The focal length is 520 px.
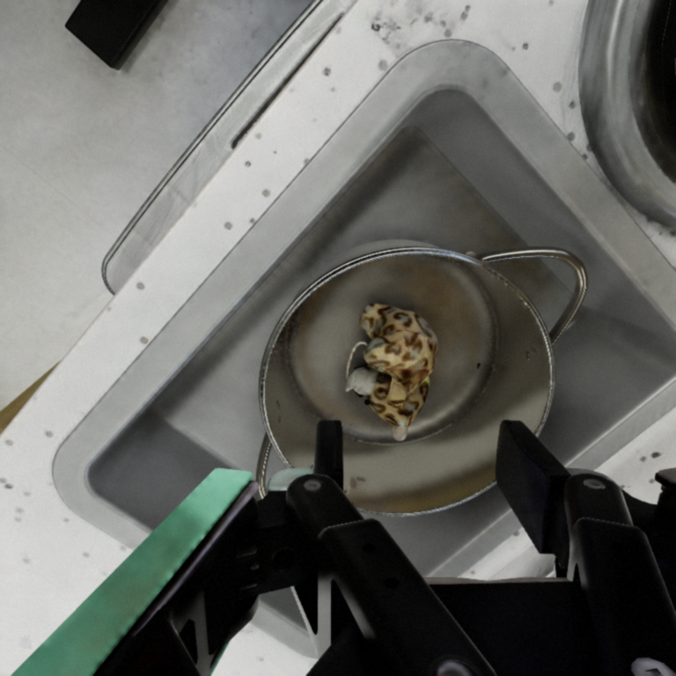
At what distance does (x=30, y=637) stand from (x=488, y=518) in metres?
0.237

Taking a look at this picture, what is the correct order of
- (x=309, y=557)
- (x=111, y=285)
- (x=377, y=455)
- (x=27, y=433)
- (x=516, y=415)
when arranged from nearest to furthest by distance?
1. (x=309, y=557)
2. (x=27, y=433)
3. (x=516, y=415)
4. (x=377, y=455)
5. (x=111, y=285)

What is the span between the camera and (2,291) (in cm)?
77.0

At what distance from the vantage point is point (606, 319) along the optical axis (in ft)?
0.868

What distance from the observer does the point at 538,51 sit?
17.7 cm

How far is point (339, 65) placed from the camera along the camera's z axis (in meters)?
0.176

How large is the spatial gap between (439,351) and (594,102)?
0.143 metres

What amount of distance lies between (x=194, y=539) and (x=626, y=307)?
0.711ft

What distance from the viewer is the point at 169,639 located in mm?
74

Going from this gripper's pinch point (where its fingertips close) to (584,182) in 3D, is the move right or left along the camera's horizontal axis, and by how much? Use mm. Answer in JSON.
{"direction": "right", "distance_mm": 65}

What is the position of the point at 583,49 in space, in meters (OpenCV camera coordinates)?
(0.083, -0.098, 0.176)

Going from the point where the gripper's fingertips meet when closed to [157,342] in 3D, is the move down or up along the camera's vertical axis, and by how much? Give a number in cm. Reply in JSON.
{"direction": "up", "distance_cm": 3.2}

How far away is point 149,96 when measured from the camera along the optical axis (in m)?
0.686

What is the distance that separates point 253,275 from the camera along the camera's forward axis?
198mm

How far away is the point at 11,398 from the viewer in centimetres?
83.1

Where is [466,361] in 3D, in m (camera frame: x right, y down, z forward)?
(0.071, 0.013, 0.288)

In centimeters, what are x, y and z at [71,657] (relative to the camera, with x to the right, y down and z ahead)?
(-3.5, 4.1, 6.7)

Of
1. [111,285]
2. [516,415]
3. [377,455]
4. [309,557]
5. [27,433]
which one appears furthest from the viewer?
[111,285]

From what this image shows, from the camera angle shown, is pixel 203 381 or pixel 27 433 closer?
pixel 27 433

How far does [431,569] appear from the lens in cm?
25.5

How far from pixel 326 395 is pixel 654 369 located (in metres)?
0.162

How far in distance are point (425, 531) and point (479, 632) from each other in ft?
0.667

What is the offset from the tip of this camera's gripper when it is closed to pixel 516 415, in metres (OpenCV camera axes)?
(0.061, 0.004, 0.085)

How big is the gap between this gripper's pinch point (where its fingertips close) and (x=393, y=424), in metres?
0.096

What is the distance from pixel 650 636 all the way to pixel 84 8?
0.779m

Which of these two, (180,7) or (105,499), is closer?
(105,499)

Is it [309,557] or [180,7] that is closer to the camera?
[309,557]
